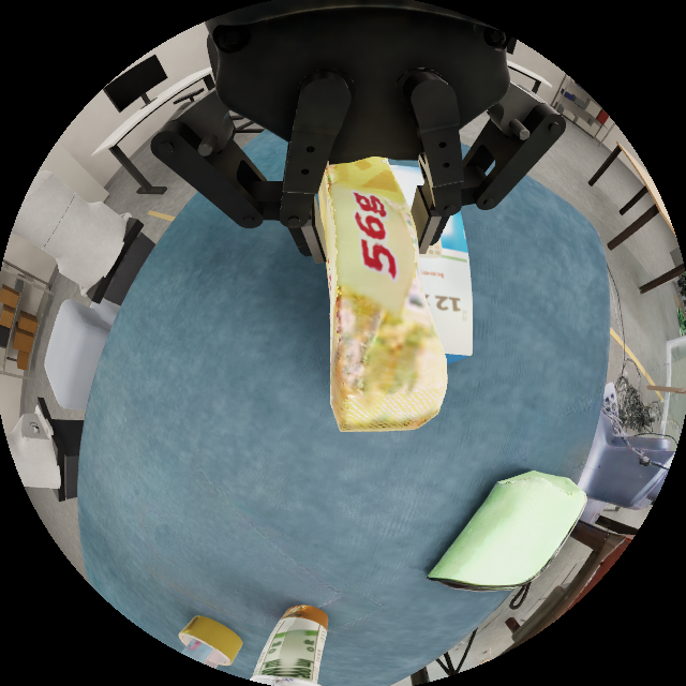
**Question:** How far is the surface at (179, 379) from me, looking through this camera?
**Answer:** It's roughly 234 millimeters from the lens.

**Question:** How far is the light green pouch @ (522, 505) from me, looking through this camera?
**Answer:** It's roughly 144 millimeters from the lens.

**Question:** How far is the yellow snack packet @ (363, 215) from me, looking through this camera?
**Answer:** It's roughly 104 millimeters from the lens.

